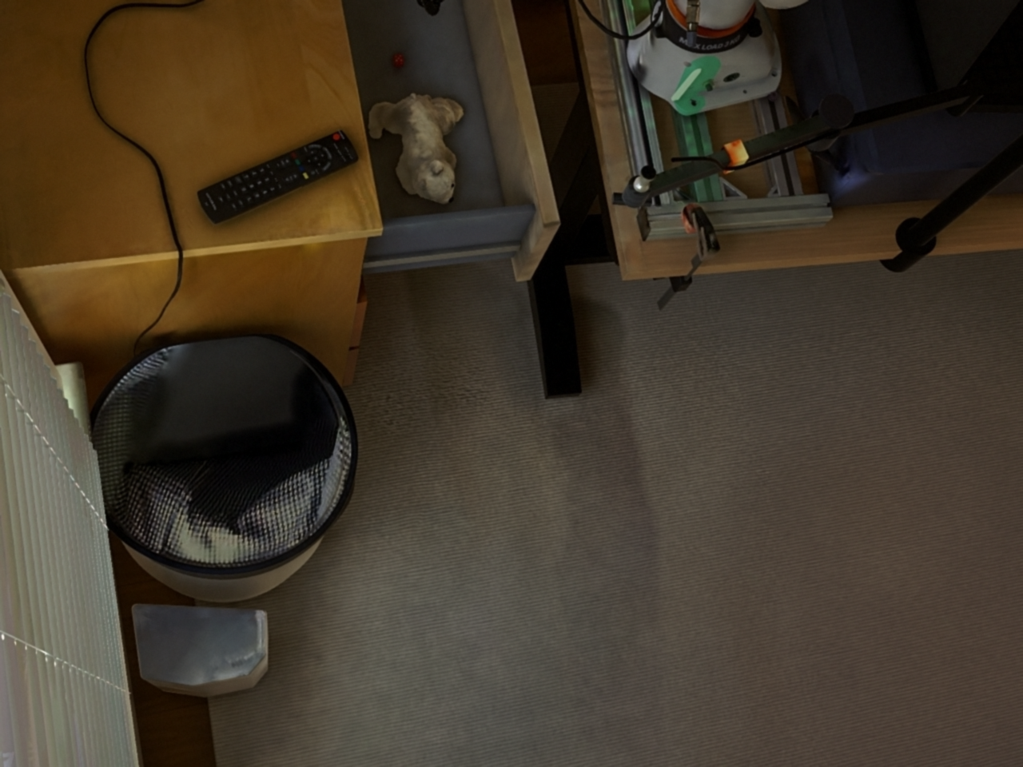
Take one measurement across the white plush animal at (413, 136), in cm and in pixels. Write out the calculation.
Real span ≈ 14.5 cm
Opposite edges: (407, 191), (418, 95)
Apparent span = √((418 - 407)² + (191 - 95)²) = 97 px
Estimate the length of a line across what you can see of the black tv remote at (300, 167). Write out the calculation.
Real span ≈ 21.3 cm
Opposite edges: (203, 210), (353, 145)
Apparent span = √((353 - 203)² + (210 - 145)²) = 163 px
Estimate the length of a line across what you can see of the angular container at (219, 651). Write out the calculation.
Real span ≈ 19.0 cm
Opposite edges: (136, 648), (267, 654)
Apparent span = √((267 - 136)² + (654 - 648)²) = 131 px
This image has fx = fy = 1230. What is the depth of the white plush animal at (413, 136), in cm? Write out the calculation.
Depth = focal length × real span / apparent span = 1230 × 14.5 / 97 = 183.9 cm
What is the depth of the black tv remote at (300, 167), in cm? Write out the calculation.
Depth = focal length × real span / apparent span = 1230 × 21.3 / 163 = 160.7 cm
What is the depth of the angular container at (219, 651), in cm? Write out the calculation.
Depth = focal length × real span / apparent span = 1230 × 19.0 / 131 = 178.4 cm
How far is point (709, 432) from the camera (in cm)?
245.2
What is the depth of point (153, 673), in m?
1.80
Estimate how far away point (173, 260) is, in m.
1.58
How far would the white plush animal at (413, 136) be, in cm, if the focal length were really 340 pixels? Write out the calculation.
Depth = focal length × real span / apparent span = 340 × 14.5 / 97 = 50.8 cm
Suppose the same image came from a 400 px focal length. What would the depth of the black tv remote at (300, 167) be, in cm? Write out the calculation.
Depth = focal length × real span / apparent span = 400 × 21.3 / 163 = 52.3 cm
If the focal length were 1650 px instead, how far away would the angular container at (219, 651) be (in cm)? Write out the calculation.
Depth = focal length × real span / apparent span = 1650 × 19.0 / 131 = 239.3 cm
